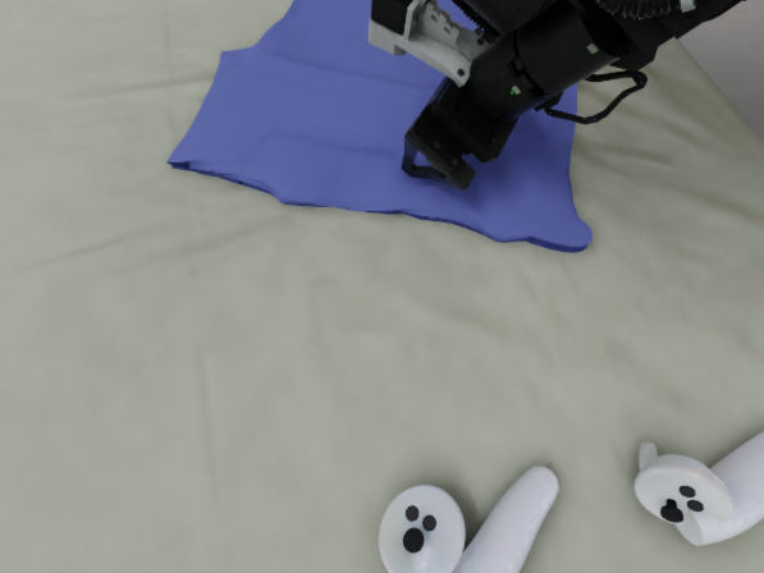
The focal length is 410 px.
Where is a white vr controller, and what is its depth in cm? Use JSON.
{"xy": [407, 542], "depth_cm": 24.3}
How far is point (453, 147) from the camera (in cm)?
33.5
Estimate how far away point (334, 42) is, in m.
0.505
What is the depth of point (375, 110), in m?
0.440
